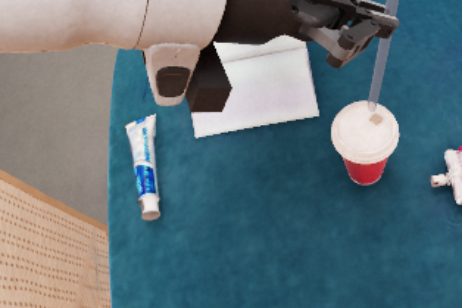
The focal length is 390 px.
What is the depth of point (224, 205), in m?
0.584
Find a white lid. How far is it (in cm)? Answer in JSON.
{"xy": [359, 128], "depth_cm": 45.1}
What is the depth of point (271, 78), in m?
0.624
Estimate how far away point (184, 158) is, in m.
0.626
